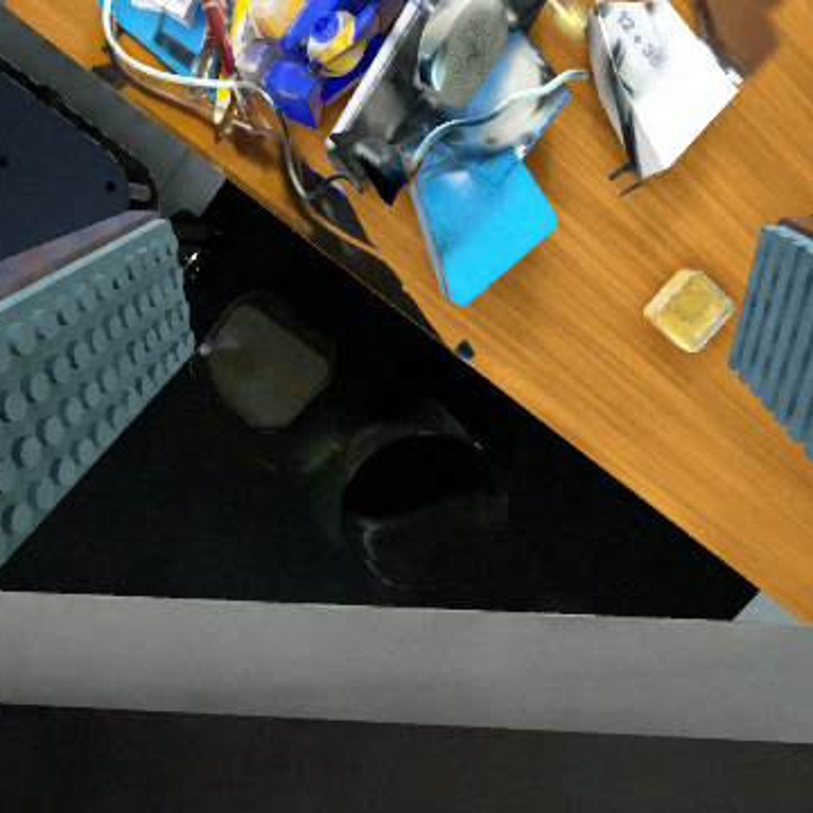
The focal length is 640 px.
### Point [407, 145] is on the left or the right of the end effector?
For point [407, 145], it's left.

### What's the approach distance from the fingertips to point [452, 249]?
351 mm ahead.

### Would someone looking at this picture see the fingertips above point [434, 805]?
Yes.

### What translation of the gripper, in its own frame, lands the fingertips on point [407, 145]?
It's 35 mm to the left, 20 mm down and 362 mm forward in the gripper's frame.

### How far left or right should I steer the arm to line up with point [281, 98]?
Something like 122 mm to the left.

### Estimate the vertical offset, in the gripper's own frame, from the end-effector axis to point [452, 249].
It's 89 mm down.

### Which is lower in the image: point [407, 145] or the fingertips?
In the image, the fingertips appear lower than point [407, 145].

